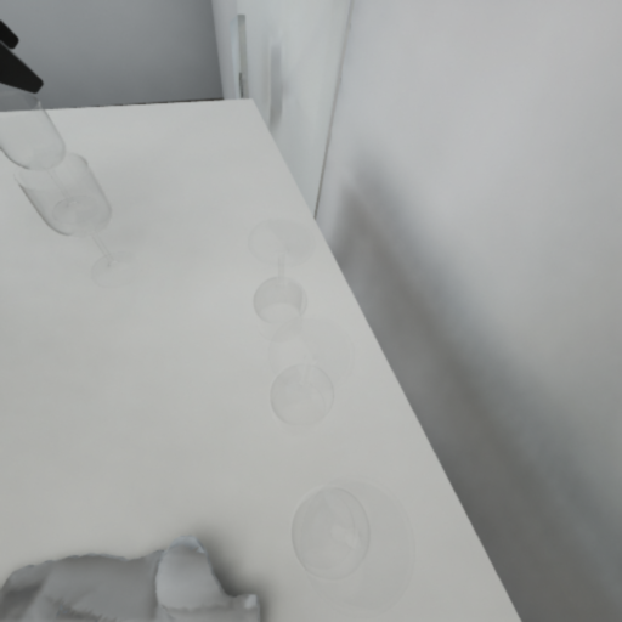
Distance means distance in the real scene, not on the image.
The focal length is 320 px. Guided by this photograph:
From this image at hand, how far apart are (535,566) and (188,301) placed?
631mm

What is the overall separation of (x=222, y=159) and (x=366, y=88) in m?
0.301

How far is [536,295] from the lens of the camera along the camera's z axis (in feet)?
1.210

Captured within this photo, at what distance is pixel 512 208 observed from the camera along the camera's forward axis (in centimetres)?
37.0

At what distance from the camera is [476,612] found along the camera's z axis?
0.794 ft

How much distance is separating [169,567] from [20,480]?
0.521 feet

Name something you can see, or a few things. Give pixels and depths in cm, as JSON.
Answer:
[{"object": "clear wine glass", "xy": [82, 201], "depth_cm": 27.2}]

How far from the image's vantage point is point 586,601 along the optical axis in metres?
0.407

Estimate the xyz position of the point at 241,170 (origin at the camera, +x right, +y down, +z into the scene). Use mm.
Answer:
(-111, -222, 501)

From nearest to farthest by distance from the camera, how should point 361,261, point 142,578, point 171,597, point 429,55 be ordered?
point 171,597 < point 142,578 < point 429,55 < point 361,261

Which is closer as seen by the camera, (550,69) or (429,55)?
(550,69)

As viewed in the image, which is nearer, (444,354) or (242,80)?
(444,354)

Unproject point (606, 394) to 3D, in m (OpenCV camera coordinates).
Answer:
(0.303, 0.085, 0.324)

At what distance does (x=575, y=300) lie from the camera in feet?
1.083

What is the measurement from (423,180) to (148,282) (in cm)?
42.5

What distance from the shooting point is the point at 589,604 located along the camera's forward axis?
40.3cm

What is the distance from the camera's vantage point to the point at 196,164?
0.498 m

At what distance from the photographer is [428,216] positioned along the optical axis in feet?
1.667
